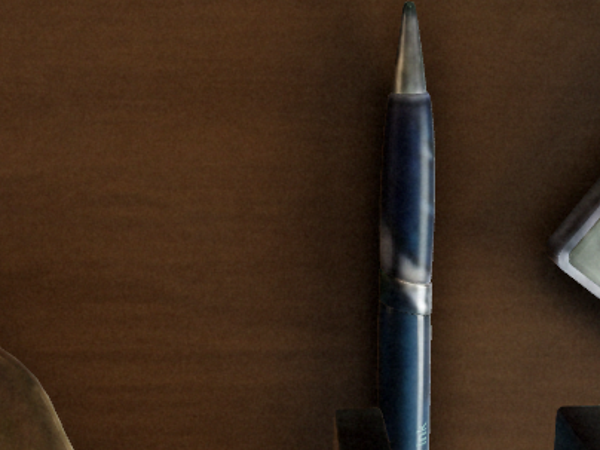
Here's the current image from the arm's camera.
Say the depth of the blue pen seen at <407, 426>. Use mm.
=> 211
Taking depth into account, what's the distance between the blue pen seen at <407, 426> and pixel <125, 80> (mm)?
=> 88
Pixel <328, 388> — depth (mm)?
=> 219
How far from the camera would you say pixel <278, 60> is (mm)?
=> 205
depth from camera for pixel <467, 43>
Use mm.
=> 205
